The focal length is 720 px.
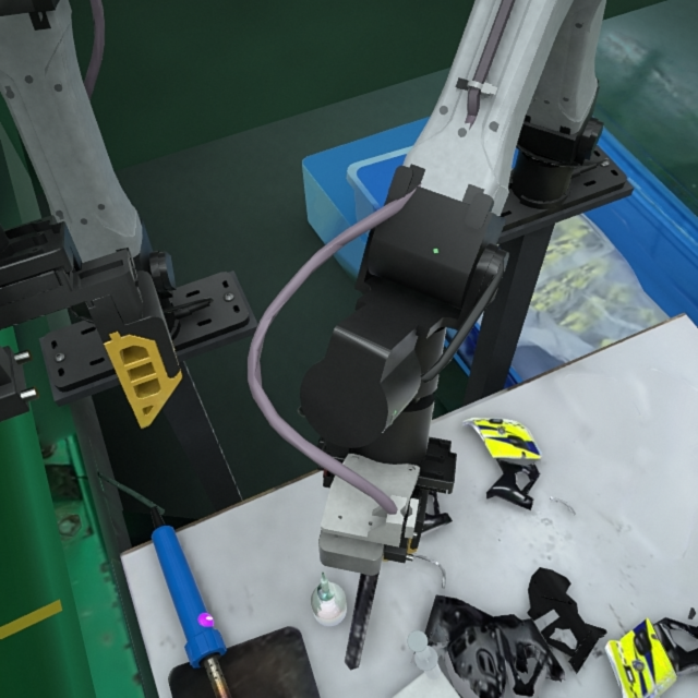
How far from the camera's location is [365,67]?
2186mm

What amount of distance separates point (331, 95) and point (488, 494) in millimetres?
1728

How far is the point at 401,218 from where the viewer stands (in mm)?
445

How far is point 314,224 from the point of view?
71.11 inches

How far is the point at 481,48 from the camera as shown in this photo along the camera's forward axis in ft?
1.375

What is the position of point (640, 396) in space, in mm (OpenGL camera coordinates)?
(283, -46, -697)

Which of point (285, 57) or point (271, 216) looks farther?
point (285, 57)

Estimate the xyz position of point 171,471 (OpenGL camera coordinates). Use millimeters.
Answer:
(-366, -253, -1487)

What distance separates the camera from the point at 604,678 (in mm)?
564

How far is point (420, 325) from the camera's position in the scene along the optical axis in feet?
1.431

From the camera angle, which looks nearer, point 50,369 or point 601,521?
point 601,521

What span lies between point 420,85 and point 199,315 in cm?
162.6

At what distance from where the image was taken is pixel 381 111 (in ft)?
6.800

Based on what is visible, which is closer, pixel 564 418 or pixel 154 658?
pixel 154 658

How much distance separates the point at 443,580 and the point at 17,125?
1.571 ft

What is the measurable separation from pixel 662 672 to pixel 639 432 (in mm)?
214

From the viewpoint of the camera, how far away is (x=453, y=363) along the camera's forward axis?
4.588 feet
